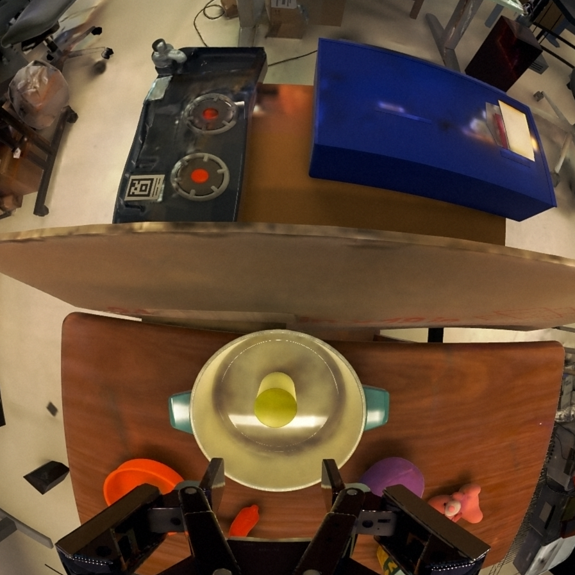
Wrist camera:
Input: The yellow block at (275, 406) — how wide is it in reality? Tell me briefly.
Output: Looks like 1.1 inches.
